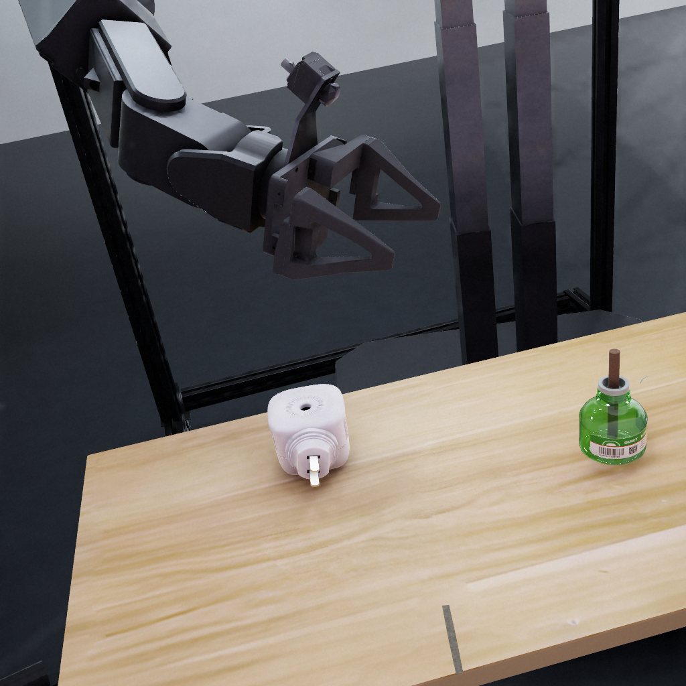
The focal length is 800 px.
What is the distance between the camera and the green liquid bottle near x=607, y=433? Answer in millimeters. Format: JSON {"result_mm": 553}
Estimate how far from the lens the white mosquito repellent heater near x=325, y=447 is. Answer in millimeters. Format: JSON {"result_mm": 576}
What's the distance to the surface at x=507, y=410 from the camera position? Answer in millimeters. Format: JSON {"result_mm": 642}
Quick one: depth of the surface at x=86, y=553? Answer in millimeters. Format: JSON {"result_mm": 568}
